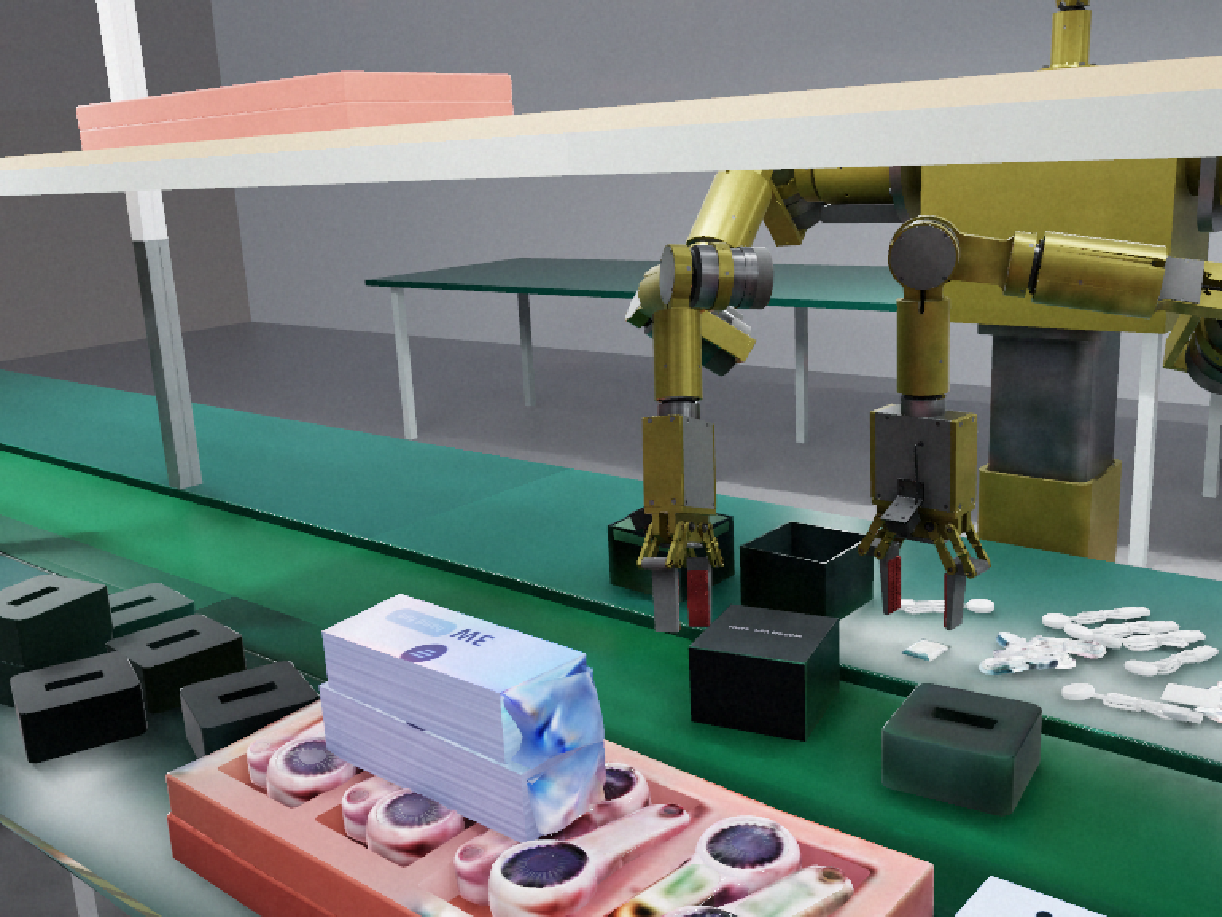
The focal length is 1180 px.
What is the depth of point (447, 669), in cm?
77.7
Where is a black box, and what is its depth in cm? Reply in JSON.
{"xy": [764, 677], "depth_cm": 103.9}
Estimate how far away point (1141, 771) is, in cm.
96.3
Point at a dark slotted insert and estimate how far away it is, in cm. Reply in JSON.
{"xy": [968, 726], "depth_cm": 94.8}
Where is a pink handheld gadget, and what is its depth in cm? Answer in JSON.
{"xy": [535, 876], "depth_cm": 70.8}
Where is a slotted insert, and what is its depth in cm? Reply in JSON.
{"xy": [72, 718], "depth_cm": 107.7}
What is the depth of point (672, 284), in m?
1.155
